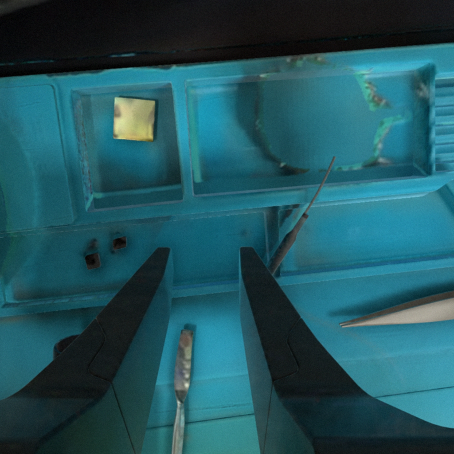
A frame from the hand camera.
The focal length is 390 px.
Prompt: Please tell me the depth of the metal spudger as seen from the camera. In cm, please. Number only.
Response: 15.4

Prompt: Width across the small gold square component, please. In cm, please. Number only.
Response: 1.4

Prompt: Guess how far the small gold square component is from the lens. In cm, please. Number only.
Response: 14.1

